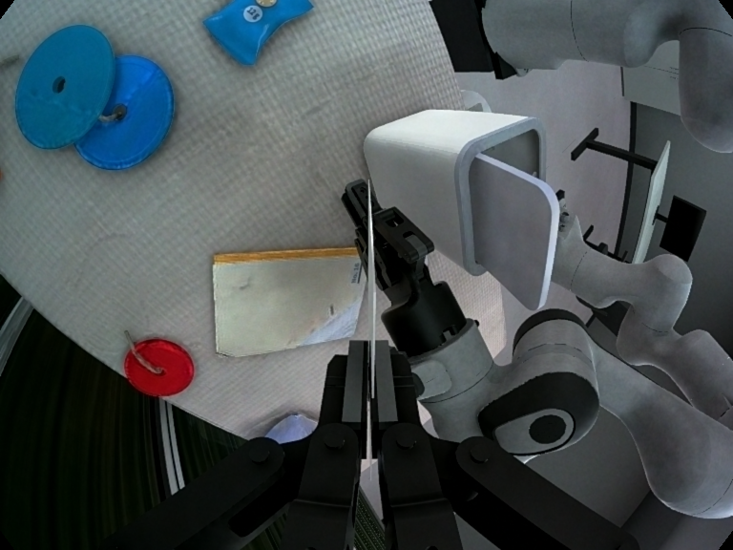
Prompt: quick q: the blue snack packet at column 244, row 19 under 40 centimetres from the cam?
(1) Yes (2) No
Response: (1) Yes

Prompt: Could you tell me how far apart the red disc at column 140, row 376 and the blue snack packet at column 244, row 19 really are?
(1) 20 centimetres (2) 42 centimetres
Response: (2) 42 centimetres

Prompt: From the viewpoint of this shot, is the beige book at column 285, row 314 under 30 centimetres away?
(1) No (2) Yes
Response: (1) No

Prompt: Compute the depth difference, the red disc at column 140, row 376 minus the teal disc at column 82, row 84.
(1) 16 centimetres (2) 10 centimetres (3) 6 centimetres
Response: (1) 16 centimetres

